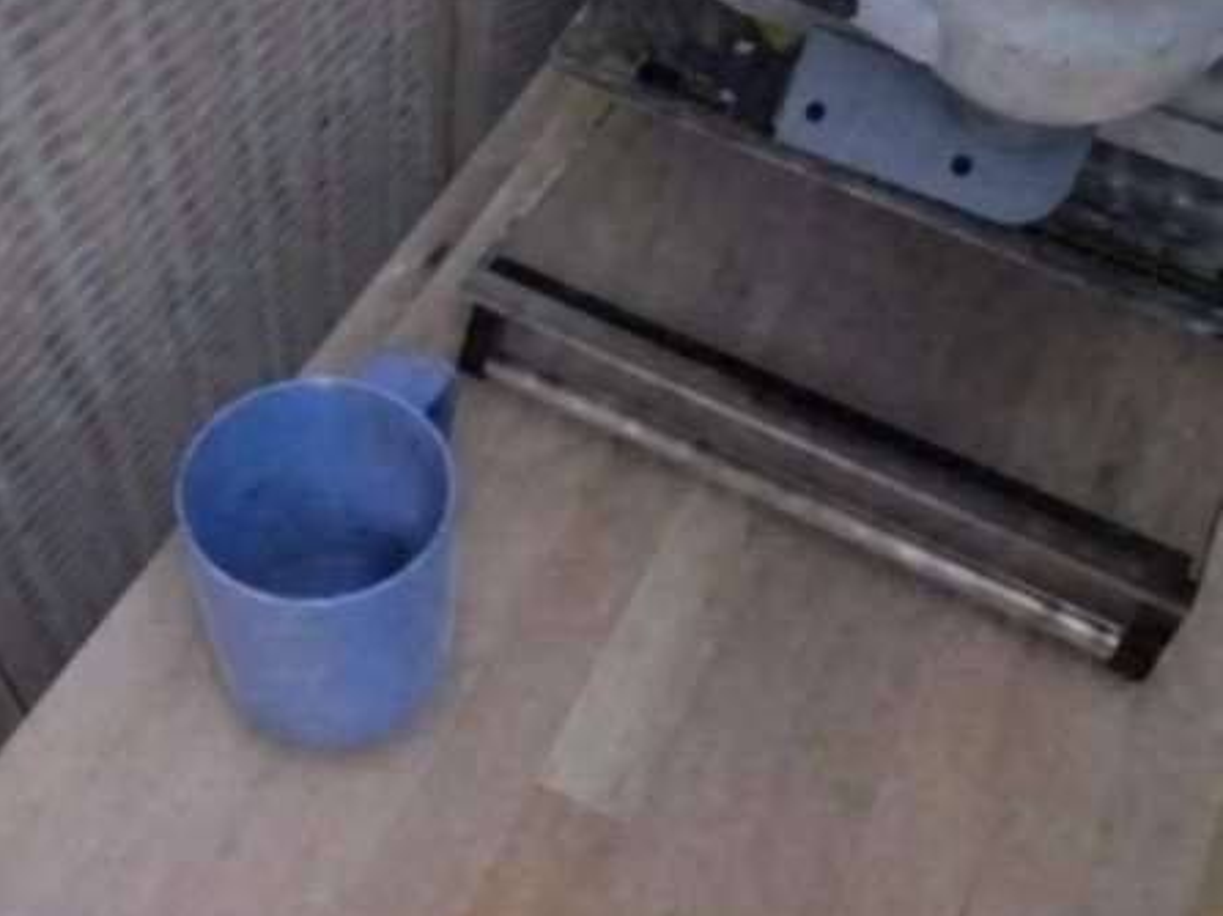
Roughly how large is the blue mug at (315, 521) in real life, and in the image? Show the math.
Real size ≈ 12.0 cm
Opposite edges: (312, 745), (317, 378)
Size in pixels = √((317 − 312)² + (745 − 378)²) = 367 px
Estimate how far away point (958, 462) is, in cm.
49.5
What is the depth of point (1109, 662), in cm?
48.3
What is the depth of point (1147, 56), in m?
0.295
